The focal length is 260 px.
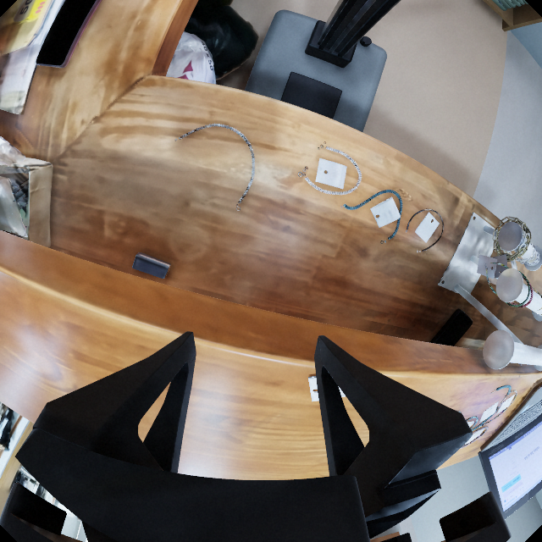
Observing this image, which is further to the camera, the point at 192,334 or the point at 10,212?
the point at 10,212

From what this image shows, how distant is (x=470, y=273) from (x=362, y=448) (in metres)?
0.436

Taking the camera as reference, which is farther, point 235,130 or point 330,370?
point 235,130

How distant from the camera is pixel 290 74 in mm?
717

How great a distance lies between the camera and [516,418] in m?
0.260

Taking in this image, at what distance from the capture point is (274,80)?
28.76 inches

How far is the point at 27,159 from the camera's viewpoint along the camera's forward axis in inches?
9.15

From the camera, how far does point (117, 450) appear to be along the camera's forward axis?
0.135ft

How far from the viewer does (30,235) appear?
9.90 inches

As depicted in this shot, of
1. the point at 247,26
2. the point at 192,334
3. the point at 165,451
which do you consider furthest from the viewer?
the point at 247,26

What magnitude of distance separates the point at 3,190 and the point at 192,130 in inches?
10.70

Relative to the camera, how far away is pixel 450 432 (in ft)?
0.126

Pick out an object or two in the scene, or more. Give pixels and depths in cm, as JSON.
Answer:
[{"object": "white display stand", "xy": [464, 279], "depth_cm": 36.8}, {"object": "small dark block", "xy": [146, 267], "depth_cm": 32.4}]

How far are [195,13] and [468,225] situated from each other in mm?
1057

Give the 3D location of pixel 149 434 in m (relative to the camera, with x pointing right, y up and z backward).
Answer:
(-0.048, -0.064, -0.078)

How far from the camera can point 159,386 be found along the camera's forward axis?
0.228 ft

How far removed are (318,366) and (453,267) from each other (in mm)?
382

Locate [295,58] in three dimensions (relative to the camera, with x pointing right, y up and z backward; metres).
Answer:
(0.089, 0.759, -0.693)
